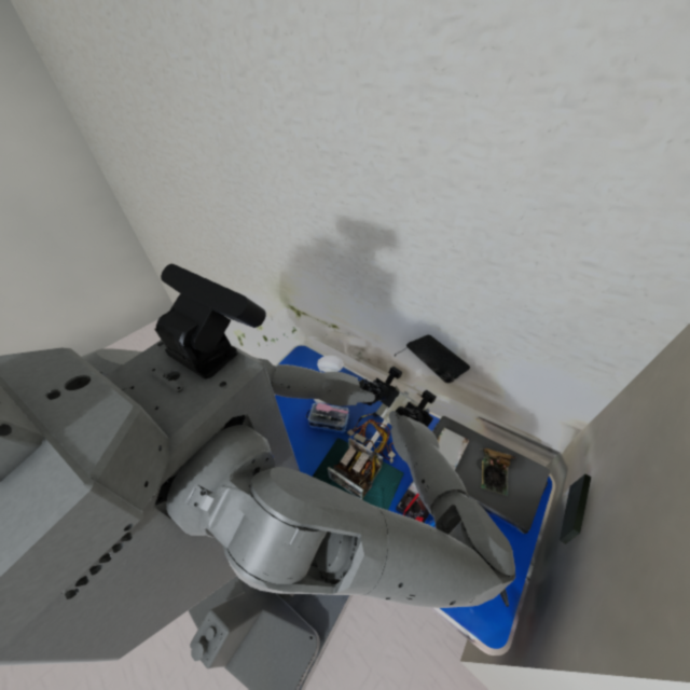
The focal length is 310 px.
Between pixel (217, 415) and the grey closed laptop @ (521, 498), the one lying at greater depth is the grey closed laptop @ (521, 498).
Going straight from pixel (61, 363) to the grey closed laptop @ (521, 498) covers one hundred twenty-three centimetres.
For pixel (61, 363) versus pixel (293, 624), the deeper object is pixel (293, 624).
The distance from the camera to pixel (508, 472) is one hundred nine centimetres.
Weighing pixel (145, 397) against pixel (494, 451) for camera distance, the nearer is pixel (145, 397).
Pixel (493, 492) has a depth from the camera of one hundred five centimetres.
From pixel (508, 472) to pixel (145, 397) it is one hundred fourteen centimetres.
